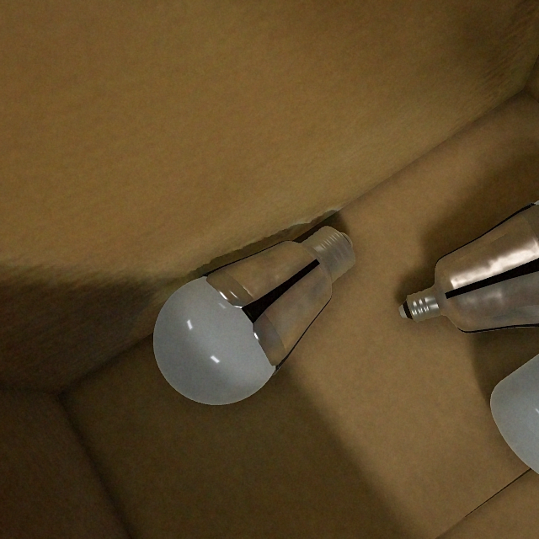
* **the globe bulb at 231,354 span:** 107 millimetres
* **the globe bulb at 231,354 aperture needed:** 51 millimetres
